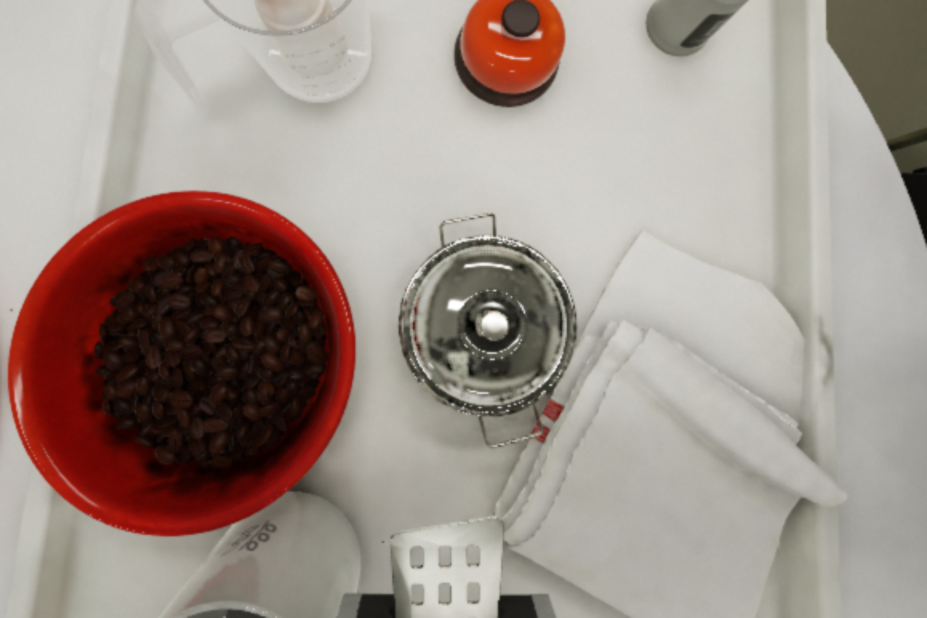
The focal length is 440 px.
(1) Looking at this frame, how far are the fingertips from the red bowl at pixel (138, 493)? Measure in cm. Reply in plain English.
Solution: The gap from the gripper tips to the red bowl at pixel (138, 493) is around 17.3 centimeters.
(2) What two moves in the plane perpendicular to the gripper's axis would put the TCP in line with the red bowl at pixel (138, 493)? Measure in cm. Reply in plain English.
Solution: To line the gripper up with the red bowl at pixel (138, 493) in its own frame, it should move 14.8 centimeters left and 1.4 centimeters down.
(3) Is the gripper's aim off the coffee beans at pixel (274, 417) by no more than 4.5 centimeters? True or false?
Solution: False
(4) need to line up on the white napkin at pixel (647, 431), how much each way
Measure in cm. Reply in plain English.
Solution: The end effector points straight at the white napkin at pixel (647, 431) after shifting 11.5 centimeters right and 0.3 centimeters up.
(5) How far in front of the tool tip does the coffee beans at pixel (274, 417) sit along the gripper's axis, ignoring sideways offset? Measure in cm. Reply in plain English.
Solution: Measured along the approach axis, the fingertips are short of the coffee beans at pixel (274, 417) by 11.1 centimeters.
